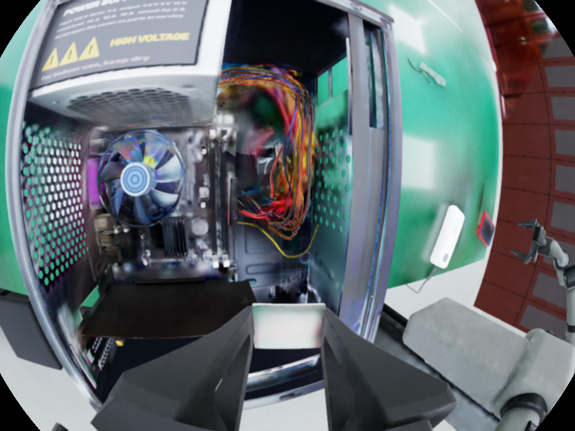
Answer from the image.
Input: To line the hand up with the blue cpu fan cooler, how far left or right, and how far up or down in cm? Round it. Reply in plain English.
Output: Needs 13 cm to the left and 6 cm up to point at the blue cpu fan cooler.
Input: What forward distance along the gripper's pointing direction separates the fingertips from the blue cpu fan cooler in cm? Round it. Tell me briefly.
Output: About 8 cm along the axis.
